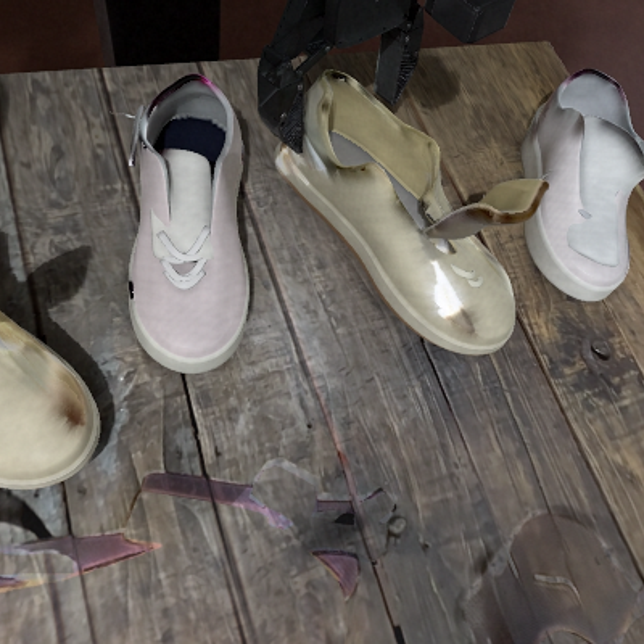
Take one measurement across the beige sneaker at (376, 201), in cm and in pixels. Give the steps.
Real size ≈ 23.9 cm
Opposite edges: (275, 148), (503, 269)
Size in pixels = √((503 - 275)² + (269 - 148)²) = 258 px
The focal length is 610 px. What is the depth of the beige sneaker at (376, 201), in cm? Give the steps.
Depth = focal length · real size / size in pixels = 610 · 23.9 / 258 = 56.5 cm
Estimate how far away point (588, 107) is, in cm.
68.5
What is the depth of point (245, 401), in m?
0.49
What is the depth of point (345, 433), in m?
0.49
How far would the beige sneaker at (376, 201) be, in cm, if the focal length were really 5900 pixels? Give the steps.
Depth = focal length · real size / size in pixels = 5900 · 23.9 / 258 = 546.6 cm
